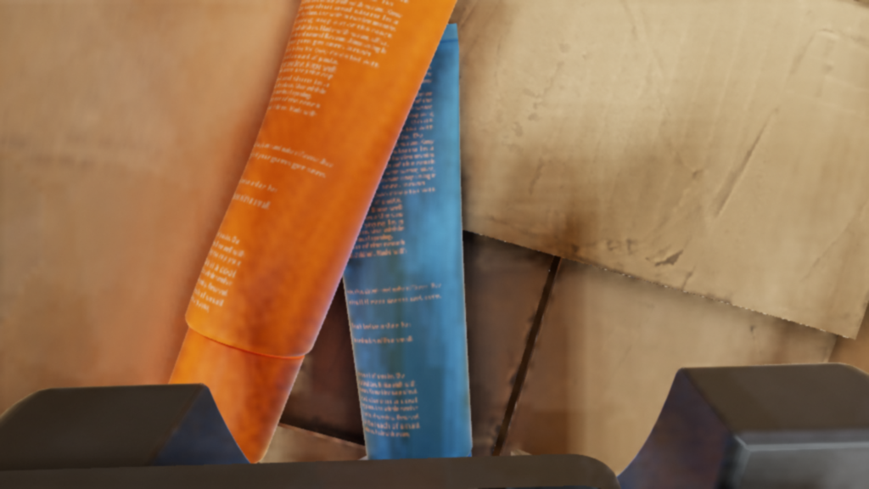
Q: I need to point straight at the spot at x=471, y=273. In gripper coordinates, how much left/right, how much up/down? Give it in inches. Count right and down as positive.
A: +0.3, -2.1
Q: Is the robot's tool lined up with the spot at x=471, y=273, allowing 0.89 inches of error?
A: No
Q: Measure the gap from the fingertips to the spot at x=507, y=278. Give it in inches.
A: 2.4
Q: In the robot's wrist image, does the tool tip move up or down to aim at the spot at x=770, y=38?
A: up
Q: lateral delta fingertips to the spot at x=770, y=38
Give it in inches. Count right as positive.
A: +3.6
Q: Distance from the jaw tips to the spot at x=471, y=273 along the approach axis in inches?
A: 1.0
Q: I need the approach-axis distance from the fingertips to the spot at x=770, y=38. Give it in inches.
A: 1.6
